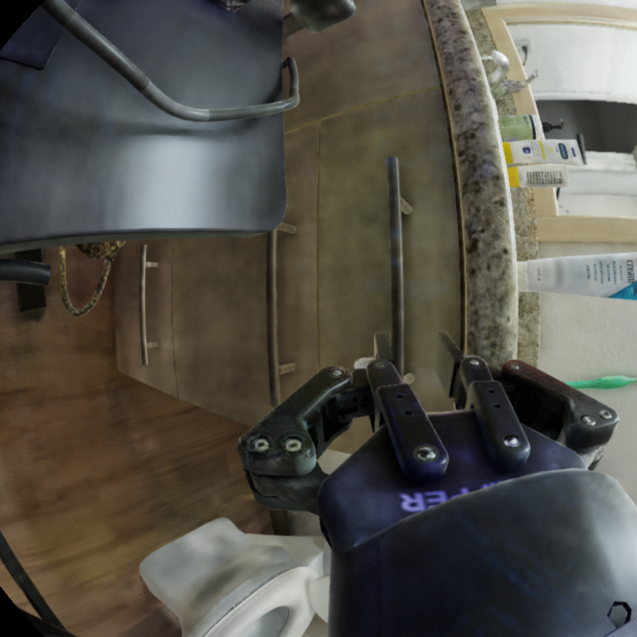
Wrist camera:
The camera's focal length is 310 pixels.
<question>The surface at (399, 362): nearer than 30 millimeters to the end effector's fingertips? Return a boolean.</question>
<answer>False</answer>
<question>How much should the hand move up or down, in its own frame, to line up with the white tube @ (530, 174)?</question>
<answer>Up: 154 millimeters.</answer>
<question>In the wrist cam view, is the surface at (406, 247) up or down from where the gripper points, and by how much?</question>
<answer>Up: 45 millimeters.</answer>
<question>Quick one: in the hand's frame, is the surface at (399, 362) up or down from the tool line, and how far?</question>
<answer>Down: 28 millimeters.</answer>
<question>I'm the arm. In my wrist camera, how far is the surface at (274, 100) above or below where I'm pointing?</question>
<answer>Up: 143 millimeters.</answer>
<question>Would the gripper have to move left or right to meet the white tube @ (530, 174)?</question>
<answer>Right.</answer>
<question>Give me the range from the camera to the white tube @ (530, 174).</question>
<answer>396 millimeters.</answer>
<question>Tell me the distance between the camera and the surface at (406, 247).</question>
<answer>246 millimeters.</answer>
